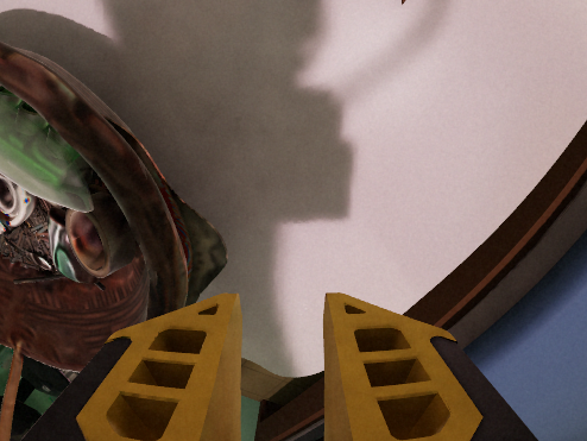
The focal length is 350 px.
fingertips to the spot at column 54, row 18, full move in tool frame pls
The TCP reaches the spot at column 54, row 18 after a tool-frame translation of 13 cm left, 8 cm up and 11 cm forward.

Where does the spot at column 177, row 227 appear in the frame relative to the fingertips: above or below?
In the frame, the spot at column 177, row 227 is above the fingertips.

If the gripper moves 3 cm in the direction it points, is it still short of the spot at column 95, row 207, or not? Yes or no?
Yes

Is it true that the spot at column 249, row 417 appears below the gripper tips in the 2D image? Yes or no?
Yes.

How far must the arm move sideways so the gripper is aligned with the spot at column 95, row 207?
Taken left-right from the claw, the spot at column 95, row 207 is located 9 cm left.

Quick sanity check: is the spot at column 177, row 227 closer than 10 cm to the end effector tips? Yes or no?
Yes

